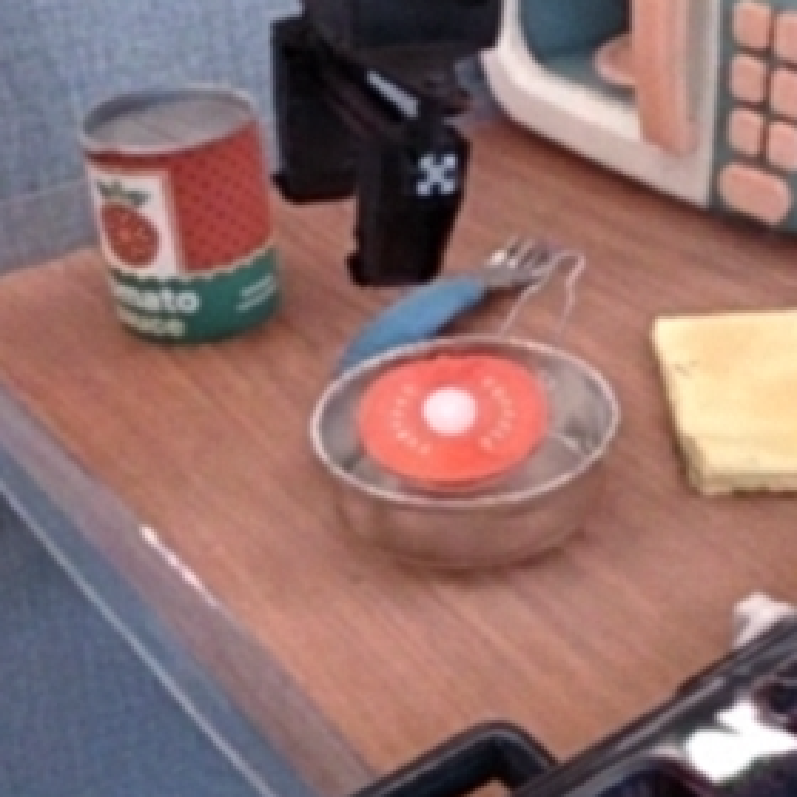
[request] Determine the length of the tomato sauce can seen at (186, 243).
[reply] approximately 103 mm
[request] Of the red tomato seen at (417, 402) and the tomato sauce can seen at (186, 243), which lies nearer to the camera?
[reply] the red tomato
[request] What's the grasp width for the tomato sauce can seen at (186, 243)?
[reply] approximately 63 mm
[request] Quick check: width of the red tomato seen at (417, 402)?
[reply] approximately 59 mm
